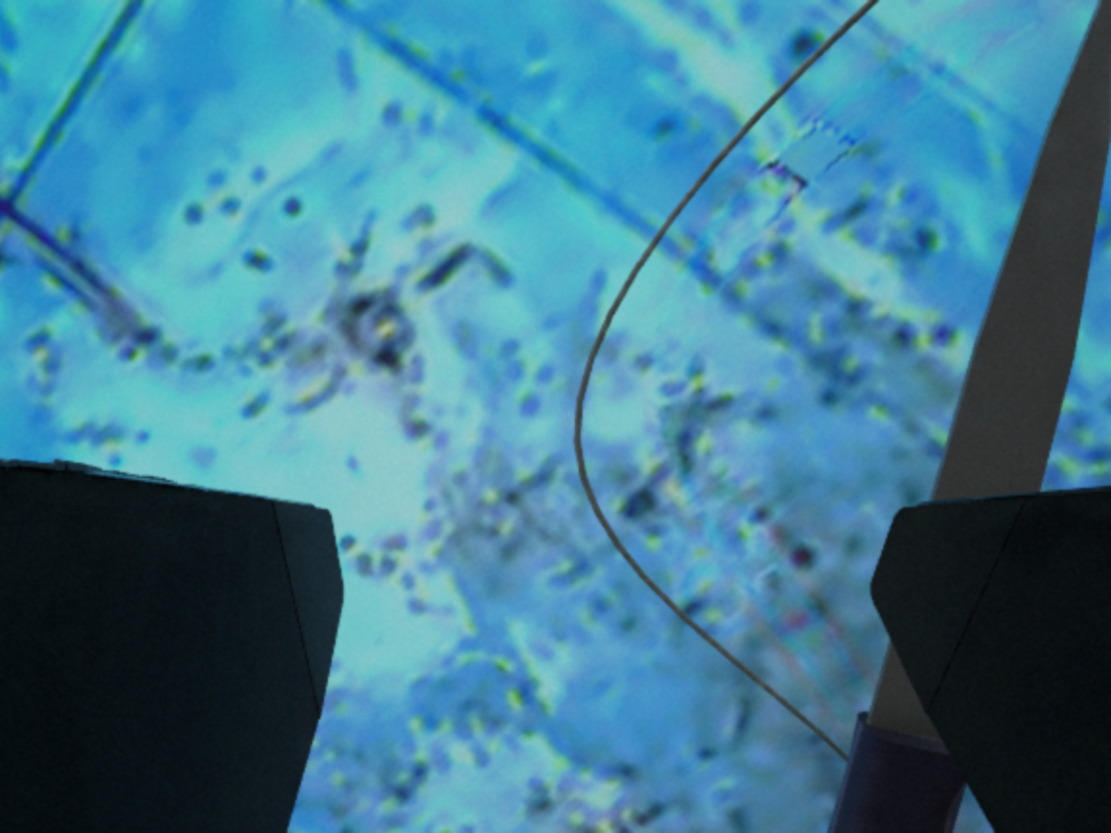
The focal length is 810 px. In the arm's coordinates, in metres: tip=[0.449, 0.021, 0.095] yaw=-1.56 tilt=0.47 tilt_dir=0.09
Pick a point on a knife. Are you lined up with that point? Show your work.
Knife: at (1038, 322)
Spot straight below the gripper: (581, 411)
Gap right in the image ≈ 0.074 m
Gap up in the image ≈ 0.016 m
Image right, in the arm's axes = (cos(yaw), sin(yaw)) = (cos(-1.56), sin(-1.56)) = (0.011, -1.000)
Image up, in the arm's axes = (-sin(yaw), cos(yaw)) = (1.000, 0.011)
Move = gap right × image right + gap up × image up = 0.074 × (0.011, -1.000) + 0.016 × (1.000, 0.011) = (0.017, -0.074) m
Goal = tip + move = (0.449, 0.021) + (0.017, -0.074) = (0.466, -0.053) m
Length of the move = √(0.017² + (-0.074)²) = 0.076 m
Lined up (within 0.02 m)? 0.076 ≥ 0.02, so no
